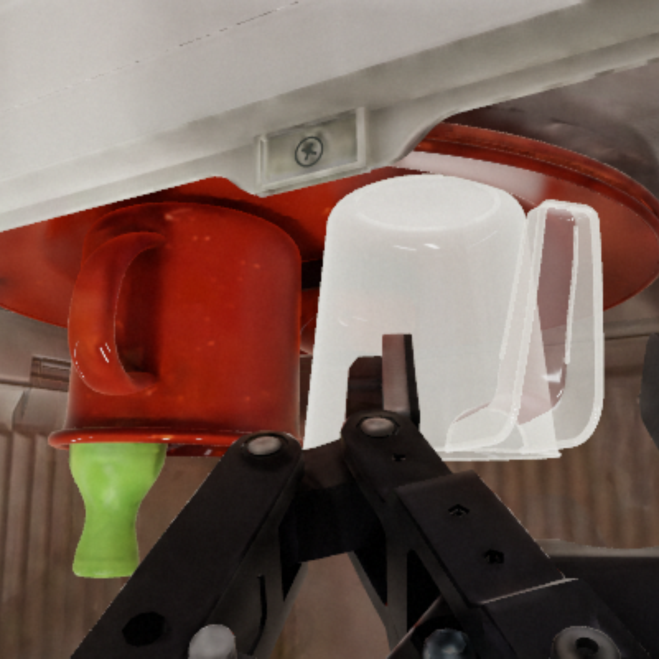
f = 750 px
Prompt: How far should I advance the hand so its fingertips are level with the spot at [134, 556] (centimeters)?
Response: 4.7 cm

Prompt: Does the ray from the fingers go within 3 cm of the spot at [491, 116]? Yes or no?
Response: No

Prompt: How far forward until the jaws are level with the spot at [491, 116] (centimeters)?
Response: 6.2 cm

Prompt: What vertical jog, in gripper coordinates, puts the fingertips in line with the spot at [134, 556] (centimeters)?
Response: Down: 9.4 cm

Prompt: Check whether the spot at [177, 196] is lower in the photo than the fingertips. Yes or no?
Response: No

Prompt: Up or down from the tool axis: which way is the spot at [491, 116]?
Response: Up

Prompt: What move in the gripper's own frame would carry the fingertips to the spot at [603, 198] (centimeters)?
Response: Right: 2.7 cm, then up: 2.9 cm, then forward: 4.2 cm

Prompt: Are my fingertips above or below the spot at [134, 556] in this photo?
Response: Above

